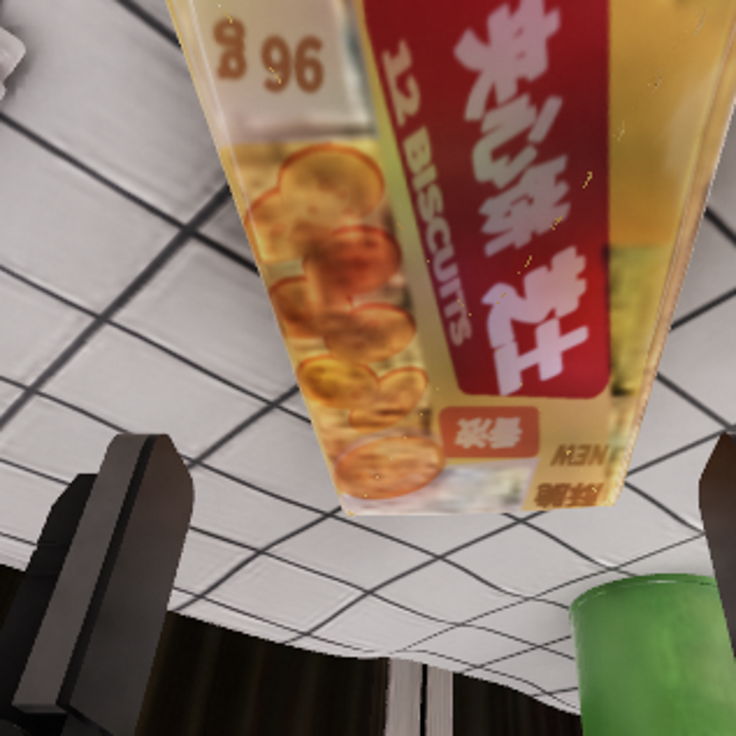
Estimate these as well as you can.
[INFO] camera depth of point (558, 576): 27 centimetres
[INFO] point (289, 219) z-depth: 12 centimetres
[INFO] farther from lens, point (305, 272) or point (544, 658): Point (544, 658)
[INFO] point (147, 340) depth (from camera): 18 centimetres
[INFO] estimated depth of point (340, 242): 12 centimetres
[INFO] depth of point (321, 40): 9 centimetres
